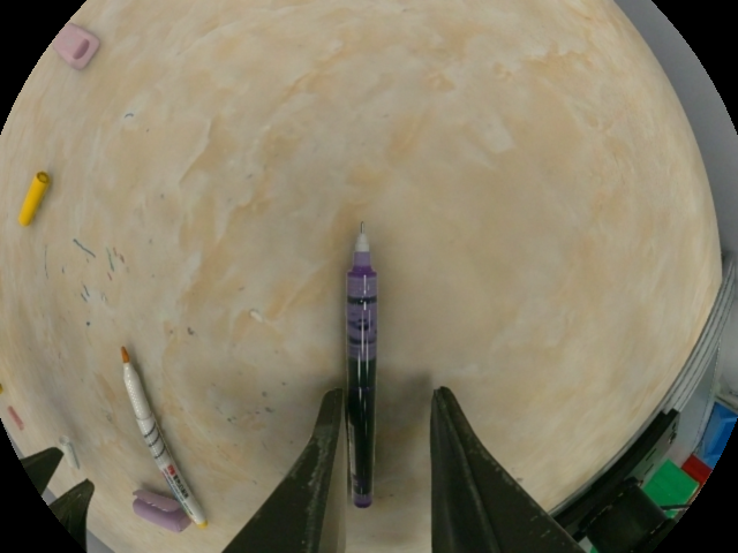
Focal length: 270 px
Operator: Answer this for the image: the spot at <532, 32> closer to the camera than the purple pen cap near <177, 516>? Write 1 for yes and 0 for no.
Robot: 1
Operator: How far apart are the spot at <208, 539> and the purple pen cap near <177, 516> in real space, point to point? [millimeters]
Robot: 63
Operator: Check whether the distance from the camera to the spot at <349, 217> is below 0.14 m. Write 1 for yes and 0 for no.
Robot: 1
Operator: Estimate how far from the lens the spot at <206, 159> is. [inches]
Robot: 3
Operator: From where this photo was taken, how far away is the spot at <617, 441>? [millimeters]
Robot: 112
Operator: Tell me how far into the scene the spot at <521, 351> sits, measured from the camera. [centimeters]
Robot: 9
